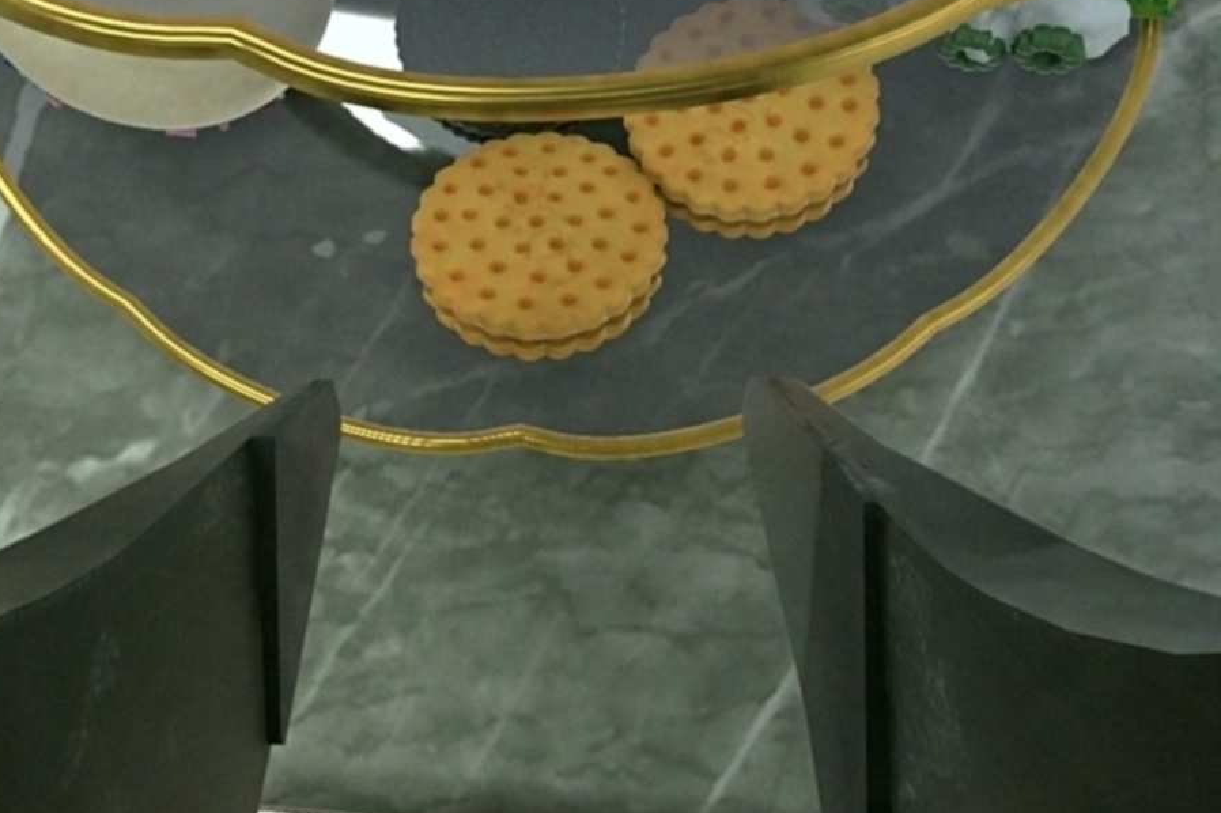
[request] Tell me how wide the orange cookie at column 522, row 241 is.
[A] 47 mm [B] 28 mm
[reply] A
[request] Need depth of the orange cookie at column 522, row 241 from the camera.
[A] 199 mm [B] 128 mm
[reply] A
